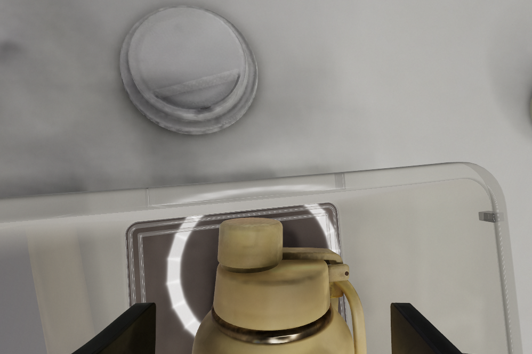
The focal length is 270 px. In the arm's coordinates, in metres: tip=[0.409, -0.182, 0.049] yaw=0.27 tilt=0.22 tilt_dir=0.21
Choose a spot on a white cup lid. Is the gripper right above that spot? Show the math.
White cup lid: pixel (192, 74)
Where the gripper would land: (270, 301)
Offset right in the image ≈ -0.043 m
Offset up in the image ≈ 0.123 m
Image right, in the arm's axes = (cos(yaw), sin(yaw)) = (cos(0.27), sin(0.27)) = (0.964, 0.267)
Image up, in the arm's axes = (-sin(yaw), cos(yaw)) = (-0.267, 0.964)
Move = offset right * image right + offset up * image up = -0.043 * (0.964, 0.267) + 0.123 * (-0.267, 0.964) = (-0.074, 0.107) m
Target = tip + move = (0.409, -0.182) + (-0.074, 0.107) = (0.335, -0.075) m
Distance to move = sqrt((-0.074)^2 + 0.107^2) = 0.130 m
Lined up (within 0.02 m)? 0.130 >= 0.02, so no
